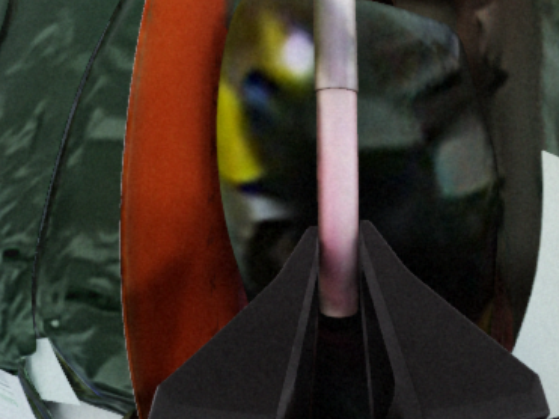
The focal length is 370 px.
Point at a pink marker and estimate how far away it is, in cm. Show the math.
Pixel: (338, 115)
Opposite edges: (336, 89), (340, 317)
Apparent span = √((340 - 336)² + (317 - 89)²) = 228 px
True span ≈ 6.7 cm
Distance = focal length × true span / apparent span = 370 × 6.7 / 228 = 10.9 cm
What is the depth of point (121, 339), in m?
0.170
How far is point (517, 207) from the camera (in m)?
0.135
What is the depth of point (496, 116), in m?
0.149
